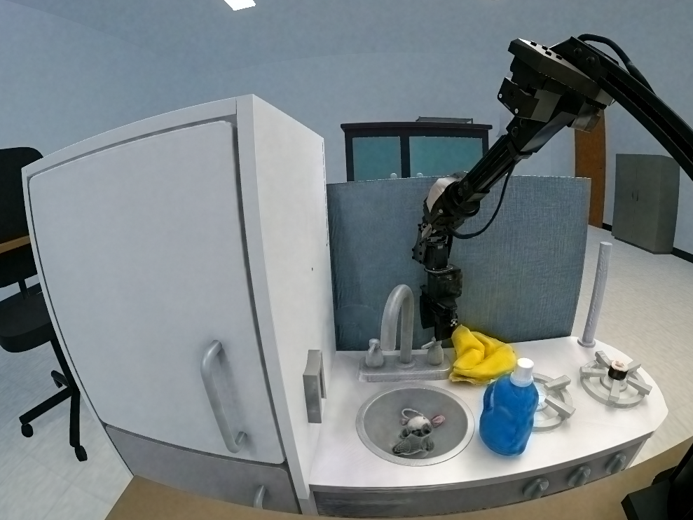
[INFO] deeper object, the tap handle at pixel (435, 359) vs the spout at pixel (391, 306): The tap handle
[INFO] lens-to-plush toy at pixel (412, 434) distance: 38.9 centimeters
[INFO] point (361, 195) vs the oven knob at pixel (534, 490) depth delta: 21.2 centimeters
